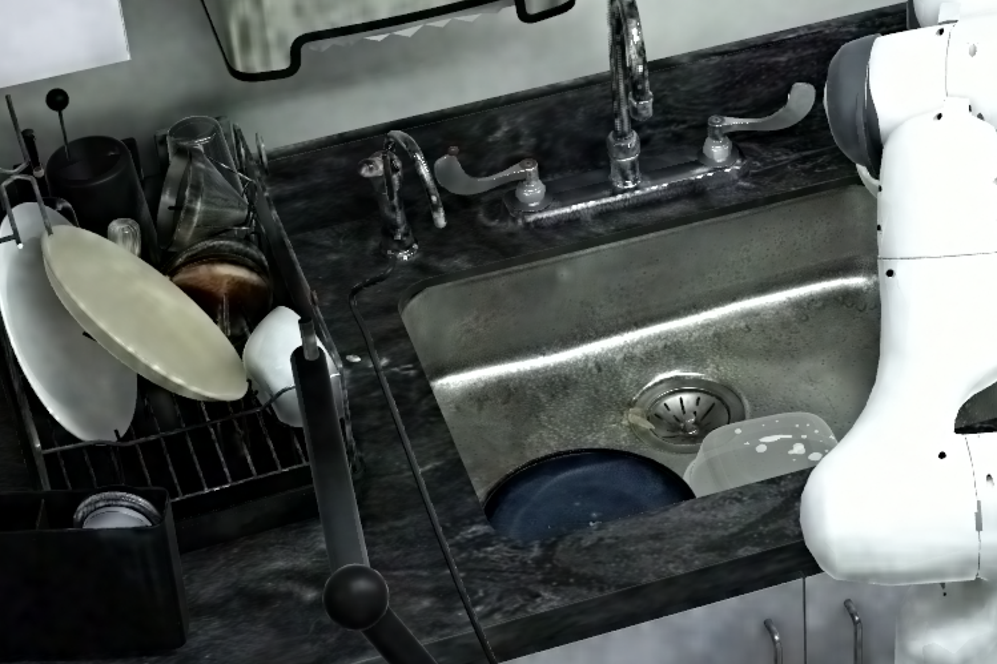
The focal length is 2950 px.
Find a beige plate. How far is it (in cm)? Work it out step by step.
Location: (167, 333)
Opposite edges: (41, 237), (241, 397)
Size in the image = √((241 - 41)² + (397 - 237)²) = 256 px
True size ≈ 21.9 cm
Depth = focal length · true size / size in the image = 2950 · 21.9 / 256 = 252.4 cm
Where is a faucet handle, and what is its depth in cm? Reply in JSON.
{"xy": [790, 113], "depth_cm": 300.1}
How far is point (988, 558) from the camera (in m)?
2.211
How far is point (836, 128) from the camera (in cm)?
231.2
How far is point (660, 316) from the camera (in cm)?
304.9
